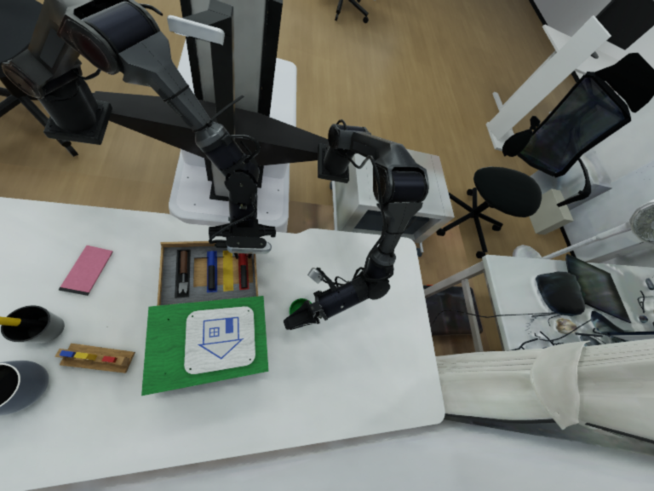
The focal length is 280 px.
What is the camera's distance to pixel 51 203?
784 millimetres

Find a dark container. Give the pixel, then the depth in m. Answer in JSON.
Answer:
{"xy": [54, 326], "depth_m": 0.642}

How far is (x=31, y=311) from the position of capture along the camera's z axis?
0.643 meters

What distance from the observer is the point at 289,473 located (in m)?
0.568

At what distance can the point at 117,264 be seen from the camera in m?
0.762

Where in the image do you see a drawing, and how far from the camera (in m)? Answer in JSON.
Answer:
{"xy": [210, 345], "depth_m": 0.631}

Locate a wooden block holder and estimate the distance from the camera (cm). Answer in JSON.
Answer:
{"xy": [113, 360], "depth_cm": 63.0}

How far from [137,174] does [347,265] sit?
4.585ft

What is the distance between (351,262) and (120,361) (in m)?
0.618

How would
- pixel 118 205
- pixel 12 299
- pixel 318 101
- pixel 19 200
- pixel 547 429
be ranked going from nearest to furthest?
pixel 547 429 < pixel 12 299 < pixel 19 200 < pixel 118 205 < pixel 318 101

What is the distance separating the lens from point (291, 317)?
0.656m

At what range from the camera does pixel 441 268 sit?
1.942 m

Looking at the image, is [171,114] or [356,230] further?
[356,230]

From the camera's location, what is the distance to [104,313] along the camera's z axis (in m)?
0.712

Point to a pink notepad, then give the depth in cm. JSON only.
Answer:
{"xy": [83, 272], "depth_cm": 73.2}

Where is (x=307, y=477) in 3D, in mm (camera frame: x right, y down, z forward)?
(-29, 431, 533)

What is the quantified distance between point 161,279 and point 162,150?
4.506ft

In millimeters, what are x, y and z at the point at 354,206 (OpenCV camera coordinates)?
(165, -206, 1497)

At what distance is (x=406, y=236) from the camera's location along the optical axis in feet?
6.048

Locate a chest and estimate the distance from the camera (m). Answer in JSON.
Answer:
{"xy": [171, 373], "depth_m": 0.598}

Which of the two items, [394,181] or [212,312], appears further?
[212,312]

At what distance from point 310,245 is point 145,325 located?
18.38 inches
